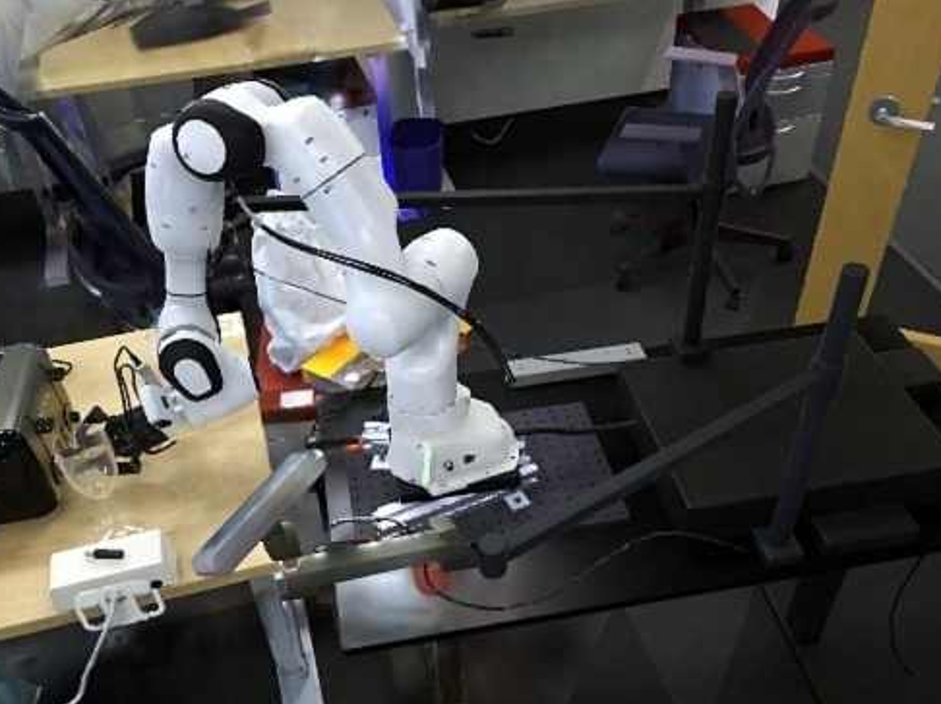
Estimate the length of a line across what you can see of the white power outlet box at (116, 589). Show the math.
Actual size ≈ 14.0 cm
Endpoints: (105, 541), (125, 626)
Apparent size = √((125 − 105)² + (626 − 541)²) = 87 px
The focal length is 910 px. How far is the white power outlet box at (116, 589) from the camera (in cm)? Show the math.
Depth = focal length × actual size ÷ apparent size = 910 × 14.0 ÷ 87 = 146.4 cm
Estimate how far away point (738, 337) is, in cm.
187.6
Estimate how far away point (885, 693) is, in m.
2.075
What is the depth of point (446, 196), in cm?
148.7
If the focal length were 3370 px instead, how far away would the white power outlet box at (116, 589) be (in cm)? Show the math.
Depth = focal length × actual size ÷ apparent size = 3370 × 14.0 ÷ 87 = 542.3 cm
